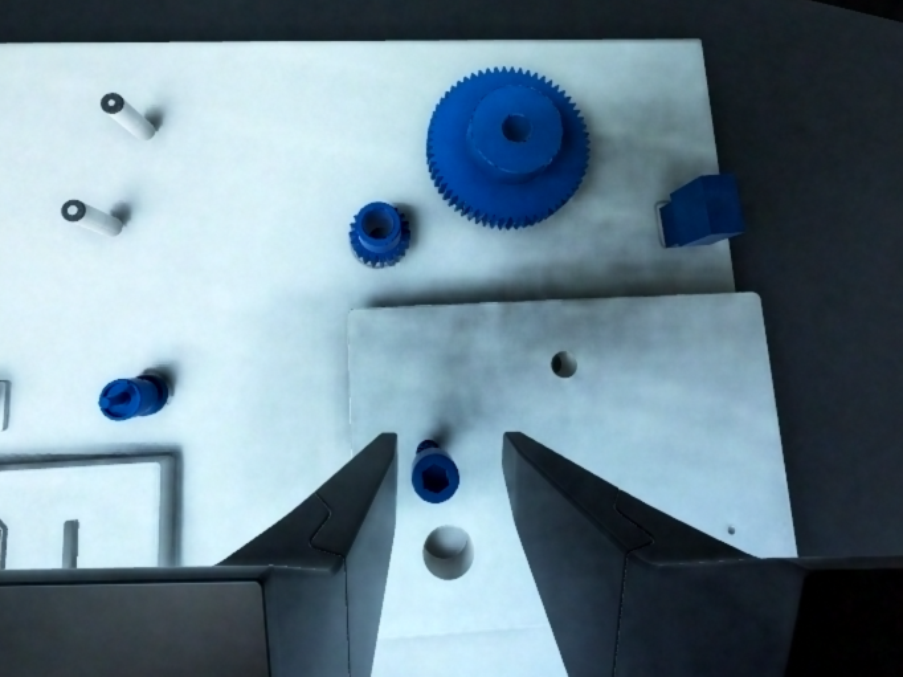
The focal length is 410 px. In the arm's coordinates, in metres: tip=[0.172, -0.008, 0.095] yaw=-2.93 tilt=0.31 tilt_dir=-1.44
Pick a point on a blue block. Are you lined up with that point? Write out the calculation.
Blue block: at (720, 209)
Where the gripper would land: (438, 428)
Error right in the picture ~ 0.095 m
Error up in the picture ~ 0.073 m
Picture right, in the arm's axes = (cos(yaw), sin(yaw)) = (cos(-2.93), sin(-2.93)) = (-0.978, -0.210)
Picture up, in the arm's axes = (-sin(yaw), cos(yaw)) = (0.210, -0.978)
Move = error right * picture right + error up * picture up = 0.095 * (-0.978, -0.210) + 0.073 * (0.210, -0.978) = (-0.078, -0.091) m
Target = tip + move = (0.172, -0.008) + (-0.078, -0.091) = (0.094, -0.099) m
Length of the move = sqrt((-0.078)**2 + (-0.091)**2) = 0.120 m
Lined up (within 0.02 m)? 0.120 >= 0.02, so no
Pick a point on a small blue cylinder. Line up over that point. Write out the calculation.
Small blue cylinder: at (119, 404)
Where the gripper would land: (438, 428)
Error right in the picture ~ -0.102 m
Error up in the picture ~ 0.009 m
Picture right, in the arm's axes = (cos(yaw), sin(yaw)) = (cos(-2.93), sin(-2.93)) = (-0.978, -0.210)
Picture up, in the arm's axes = (-sin(yaw), cos(yaw)) = (0.210, -0.978)
Move = error right * picture right + error up * picture up = -0.102 * (-0.978, -0.210) + 0.009 * (0.210, -0.978) = (0.102, 0.013) m
Target = tip + move = (0.172, -0.008) + (0.102, 0.013) = (0.274, 0.005) m
Length of the move = sqrt(0.102**2 + 0.013**2) = 0.103 m
Lined up before moving (within 0.02 m)? 0.103 >= 0.02, so no
